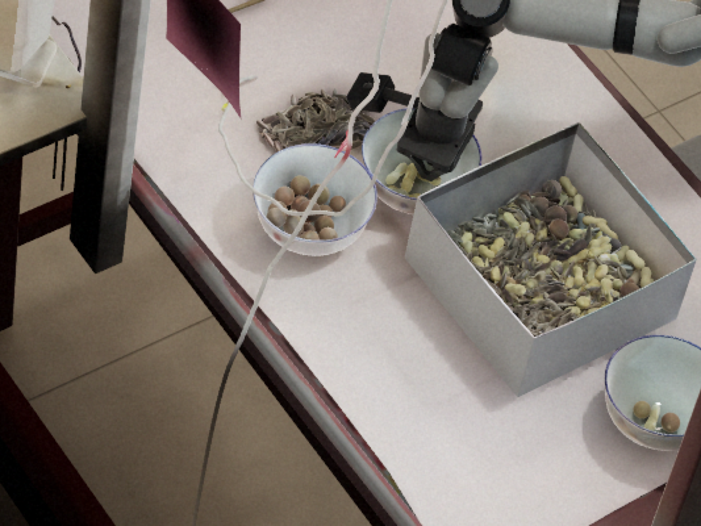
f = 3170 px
what is distance of the spot at pixel (26, 208) to the camera
(in centimeters) Roughly is fine.
455 centimeters
If you measured straight from the spot at pixel (201, 353) to the spot at pixel (560, 525) with a ruler, what would you get? (in centimeters) Roughly is fine.
112 centimeters
How far from the camera would you say the spot at pixel (201, 353) is? (in centimeters) Roughly is fine.
443 centimeters
Tell me if the spot at pixel (220, 4) is nearer to the camera than 400 centimeters. Reply YES or NO.
YES
Looking at this photo, what's the depth of the spot at pixel (290, 233)? (in centimeters) Roughly is fine.
357 centimeters
Could you check which is nearer to the camera, the spot at pixel (224, 404) or the spot at pixel (560, 525)?
The spot at pixel (560, 525)
